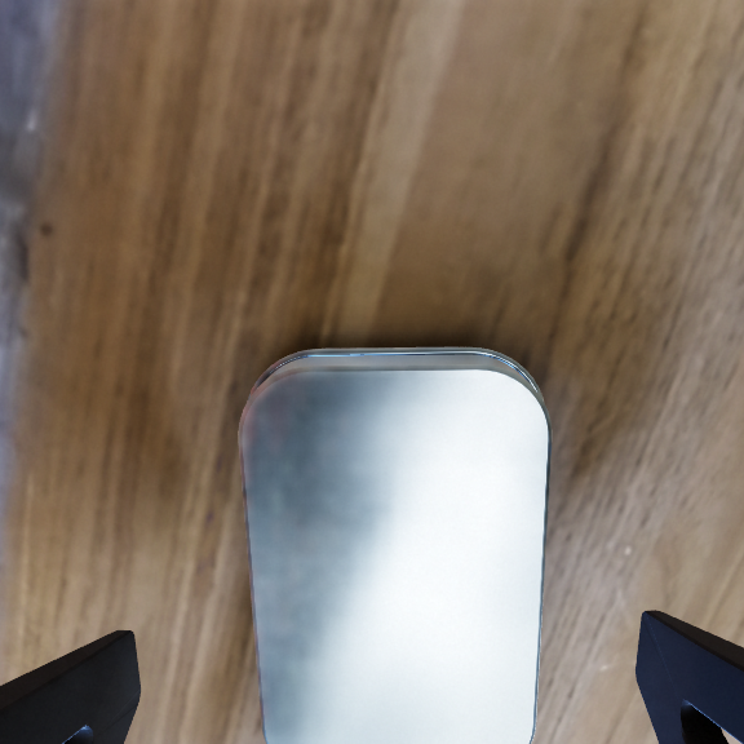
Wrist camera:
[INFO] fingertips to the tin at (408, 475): 3 cm
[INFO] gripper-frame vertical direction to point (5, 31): up
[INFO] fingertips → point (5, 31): 14 cm
